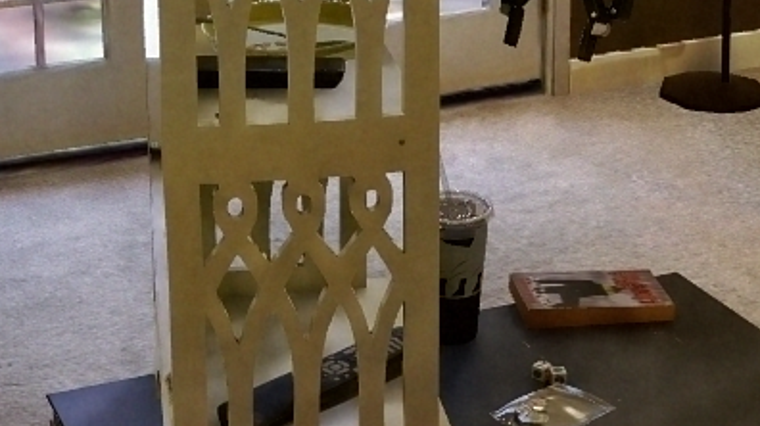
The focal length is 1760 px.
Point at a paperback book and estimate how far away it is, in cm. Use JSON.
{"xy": [630, 296], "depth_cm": 206.0}
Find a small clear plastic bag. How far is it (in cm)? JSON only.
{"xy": [555, 413], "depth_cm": 180.5}
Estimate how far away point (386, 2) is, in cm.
145.9
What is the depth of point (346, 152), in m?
1.486
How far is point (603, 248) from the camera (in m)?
3.211
